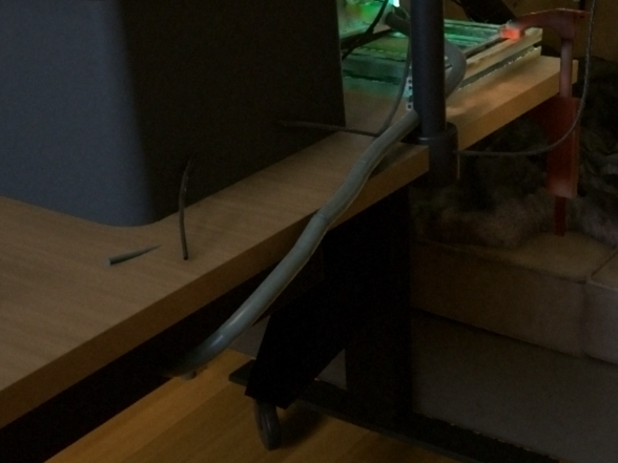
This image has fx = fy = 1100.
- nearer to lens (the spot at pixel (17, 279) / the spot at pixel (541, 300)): spot at pixel (17, 279)
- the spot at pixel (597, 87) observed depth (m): 1.92
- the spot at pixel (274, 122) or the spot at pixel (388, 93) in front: spot at pixel (274, 122)
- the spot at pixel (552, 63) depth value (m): 1.40
